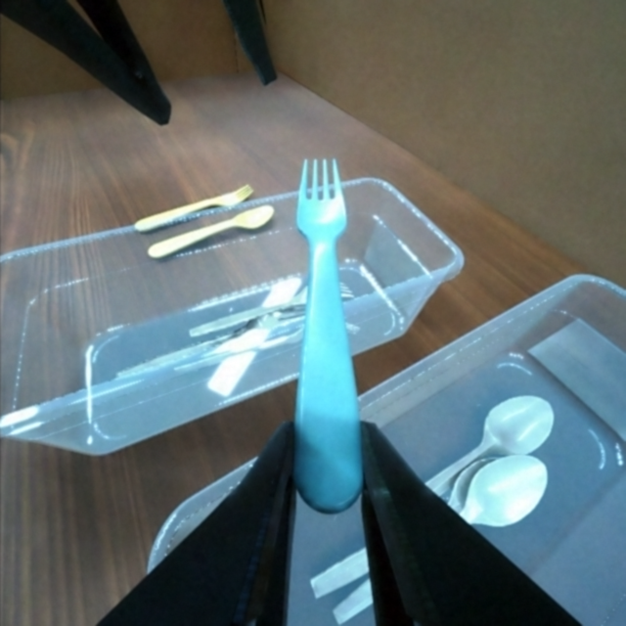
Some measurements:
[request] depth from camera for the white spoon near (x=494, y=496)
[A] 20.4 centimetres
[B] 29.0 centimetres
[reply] [A]
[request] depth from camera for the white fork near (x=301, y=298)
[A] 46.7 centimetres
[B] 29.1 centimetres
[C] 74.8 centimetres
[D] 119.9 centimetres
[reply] [B]
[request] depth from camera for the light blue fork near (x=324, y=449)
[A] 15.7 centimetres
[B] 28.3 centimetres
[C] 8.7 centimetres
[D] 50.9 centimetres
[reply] [C]
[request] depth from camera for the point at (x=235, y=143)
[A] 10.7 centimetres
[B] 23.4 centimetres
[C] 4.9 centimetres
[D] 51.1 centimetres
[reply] [D]
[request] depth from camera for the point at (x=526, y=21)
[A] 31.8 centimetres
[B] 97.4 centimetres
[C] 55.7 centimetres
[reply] [A]
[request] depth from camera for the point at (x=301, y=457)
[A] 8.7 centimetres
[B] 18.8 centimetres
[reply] [A]
